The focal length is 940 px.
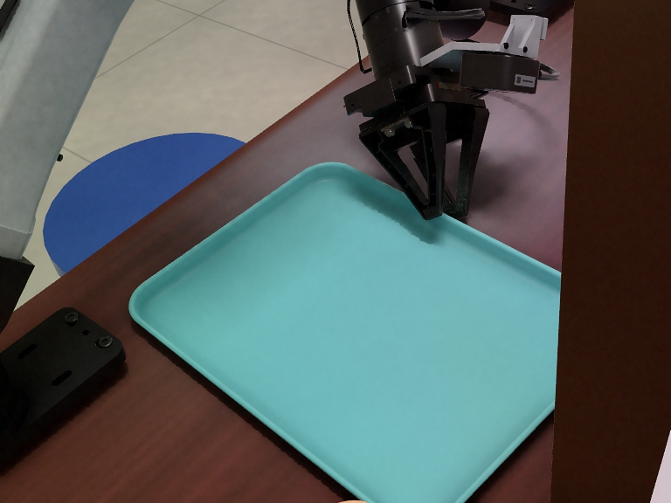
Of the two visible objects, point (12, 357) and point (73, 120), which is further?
point (12, 357)

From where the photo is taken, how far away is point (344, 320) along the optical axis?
0.65 m

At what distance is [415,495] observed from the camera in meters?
0.54

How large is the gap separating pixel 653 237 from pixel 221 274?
1.397 ft

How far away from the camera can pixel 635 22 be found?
10.85 inches

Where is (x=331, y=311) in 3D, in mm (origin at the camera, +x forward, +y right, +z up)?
(656, -3, -42)

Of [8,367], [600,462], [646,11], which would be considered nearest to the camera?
[646,11]

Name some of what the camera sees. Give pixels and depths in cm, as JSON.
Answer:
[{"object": "teal tray", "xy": [406, 325], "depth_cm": 63.7}]

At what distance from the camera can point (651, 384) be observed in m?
0.36

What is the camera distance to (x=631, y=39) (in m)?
0.28

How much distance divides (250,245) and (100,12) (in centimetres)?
25.0

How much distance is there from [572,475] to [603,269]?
13.7 cm

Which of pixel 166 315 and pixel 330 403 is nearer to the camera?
pixel 330 403

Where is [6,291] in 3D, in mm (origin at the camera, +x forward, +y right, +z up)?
(533, -187, -23)

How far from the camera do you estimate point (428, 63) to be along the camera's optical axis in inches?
26.03

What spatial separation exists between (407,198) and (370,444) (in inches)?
8.60

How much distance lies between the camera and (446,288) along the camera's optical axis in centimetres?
65.8

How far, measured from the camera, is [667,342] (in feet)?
1.13
